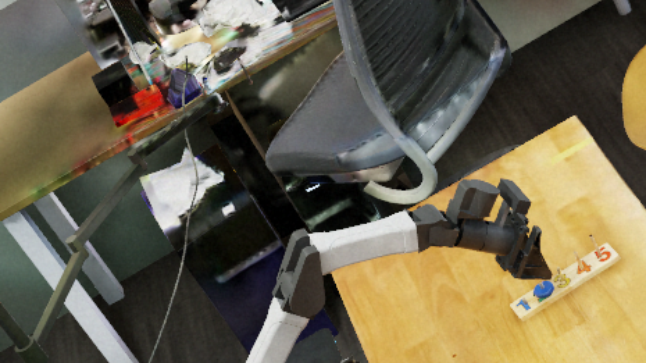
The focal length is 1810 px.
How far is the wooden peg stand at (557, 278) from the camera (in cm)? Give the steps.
True span ~ 21.5 cm
Edge pixels: (512, 309), (608, 244)
Span in the image = sqrt((608 - 512)**2 + (309 - 244)**2) = 116 px
Depth = focal length * true span / span in the image = 1810 * 21.5 / 116 = 335.5 cm
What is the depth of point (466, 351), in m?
3.319
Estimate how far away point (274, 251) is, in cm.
471.5
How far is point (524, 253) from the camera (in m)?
3.212
